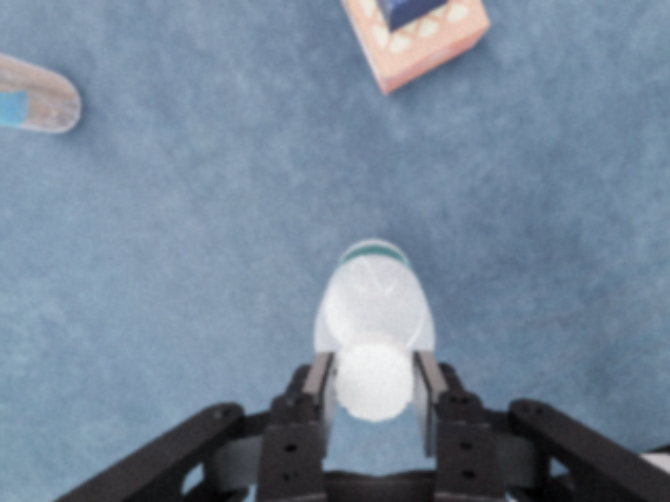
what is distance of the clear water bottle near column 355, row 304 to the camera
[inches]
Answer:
6.7 inches
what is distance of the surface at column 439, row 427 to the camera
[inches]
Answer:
3.4 inches
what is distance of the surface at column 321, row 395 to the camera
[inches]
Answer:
4.7 inches
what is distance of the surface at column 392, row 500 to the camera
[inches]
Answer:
2.9 inches
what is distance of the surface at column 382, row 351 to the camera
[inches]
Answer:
5.6 inches
